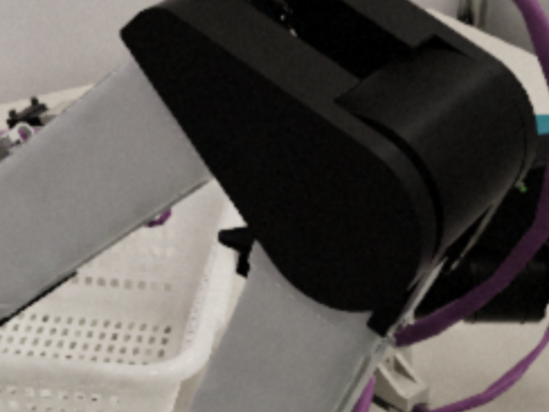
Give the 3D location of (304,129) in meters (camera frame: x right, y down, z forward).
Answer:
(0.009, -0.024, 0.431)

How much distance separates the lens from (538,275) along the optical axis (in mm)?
874

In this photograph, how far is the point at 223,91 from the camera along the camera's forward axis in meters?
0.44

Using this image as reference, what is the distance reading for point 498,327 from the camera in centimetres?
106.0

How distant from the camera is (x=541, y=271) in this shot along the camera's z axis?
0.88 m

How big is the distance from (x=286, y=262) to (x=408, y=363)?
0.38 metres

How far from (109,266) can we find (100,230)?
50.7cm

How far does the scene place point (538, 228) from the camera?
1.489ft

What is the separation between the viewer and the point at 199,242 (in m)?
1.03

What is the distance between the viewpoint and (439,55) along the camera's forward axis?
48.1 cm

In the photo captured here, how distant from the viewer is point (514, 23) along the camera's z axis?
169.1 cm

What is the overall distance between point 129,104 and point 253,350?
0.10 metres

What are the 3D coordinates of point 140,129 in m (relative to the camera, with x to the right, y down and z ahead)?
(-0.048, -0.028, 0.497)

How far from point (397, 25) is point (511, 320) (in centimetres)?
44.4

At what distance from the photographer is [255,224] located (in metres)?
0.46

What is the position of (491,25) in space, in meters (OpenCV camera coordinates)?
(0.271, -0.225, 1.724)

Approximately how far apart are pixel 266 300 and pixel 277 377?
3.5 centimetres

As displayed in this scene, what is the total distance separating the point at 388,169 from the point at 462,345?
0.64m
